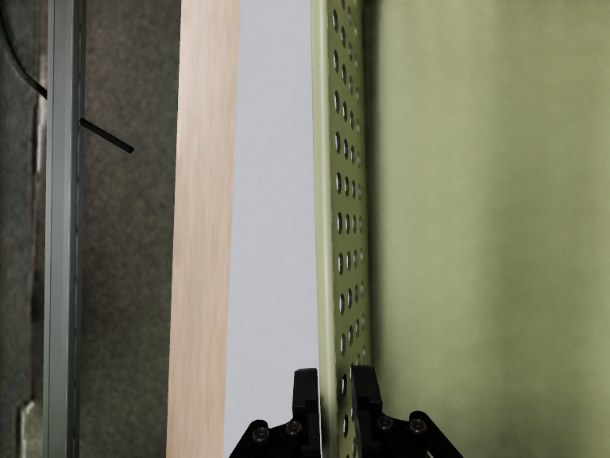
How much distance separates the camera from the point at (390, 250)? Measure in meters.
The camera is 0.236 m from the point at (390, 250).
Can you tell how far the point at (327, 140) is from the camera? Measure in meters.
I'd estimate 0.163 m.
Measured from the camera, is the point at (250, 172) farther than the point at (520, 312)? (yes/no)
yes
